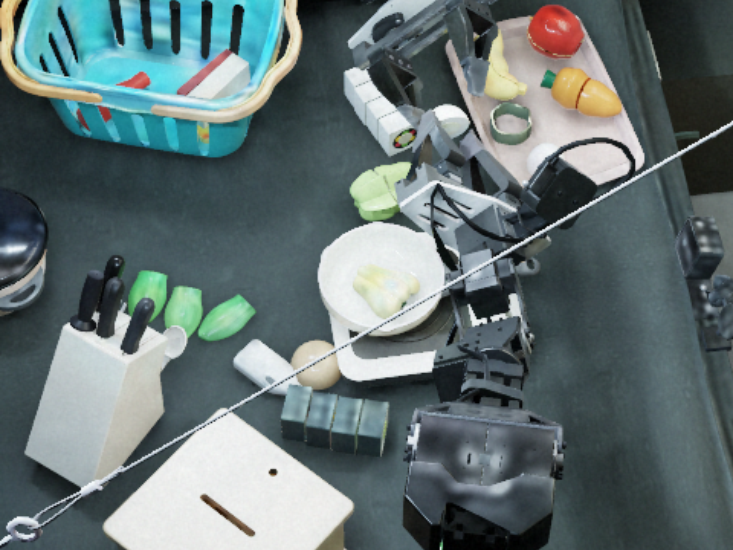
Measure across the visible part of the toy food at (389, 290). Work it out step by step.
True size ≈ 5.2 cm
Edges: (365, 265), (404, 305)
Size in the image = √((404 - 365)² + (305 - 265)²) = 56 px
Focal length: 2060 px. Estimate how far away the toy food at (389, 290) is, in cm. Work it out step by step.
Distance from the camera = focal length × true size / size in the image = 2060 × 5.2 / 56 = 191.3 cm
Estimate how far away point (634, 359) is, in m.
1.94
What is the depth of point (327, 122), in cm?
208.4
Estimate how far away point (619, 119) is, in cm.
209.6
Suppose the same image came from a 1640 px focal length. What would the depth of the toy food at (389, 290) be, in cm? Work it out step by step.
Distance from the camera = focal length × true size / size in the image = 1640 × 5.2 / 56 = 152.3 cm
